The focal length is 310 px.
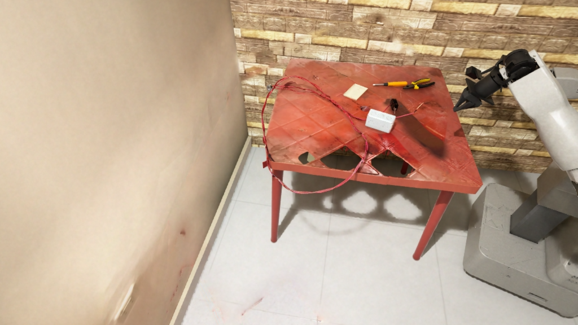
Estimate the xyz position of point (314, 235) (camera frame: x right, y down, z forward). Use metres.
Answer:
(0.149, 0.424, 1.776)

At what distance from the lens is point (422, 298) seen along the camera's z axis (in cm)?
153.5

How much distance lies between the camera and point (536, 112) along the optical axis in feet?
2.731

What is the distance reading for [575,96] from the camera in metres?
1.213

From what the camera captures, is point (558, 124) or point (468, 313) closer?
point (558, 124)

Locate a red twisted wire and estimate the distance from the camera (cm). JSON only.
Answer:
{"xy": [271, 88], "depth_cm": 148.0}

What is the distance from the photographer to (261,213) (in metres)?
1.880

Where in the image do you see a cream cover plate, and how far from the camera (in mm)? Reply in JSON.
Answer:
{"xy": [354, 92], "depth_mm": 1464}

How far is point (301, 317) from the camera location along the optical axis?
1477mm

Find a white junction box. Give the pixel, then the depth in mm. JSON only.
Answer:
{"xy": [373, 115], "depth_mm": 1255}

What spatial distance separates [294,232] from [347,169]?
0.613 m

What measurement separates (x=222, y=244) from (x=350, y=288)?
0.735 metres

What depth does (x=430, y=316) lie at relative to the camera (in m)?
1.476

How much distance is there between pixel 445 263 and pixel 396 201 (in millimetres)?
442

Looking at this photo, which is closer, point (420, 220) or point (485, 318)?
point (485, 318)

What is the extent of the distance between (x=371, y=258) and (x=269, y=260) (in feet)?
1.837

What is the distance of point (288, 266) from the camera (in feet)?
5.416

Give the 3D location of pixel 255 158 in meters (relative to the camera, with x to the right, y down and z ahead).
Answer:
(-0.240, -0.026, 2.194)

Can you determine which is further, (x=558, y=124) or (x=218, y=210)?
(x=218, y=210)

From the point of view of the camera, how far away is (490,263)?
4.680 ft
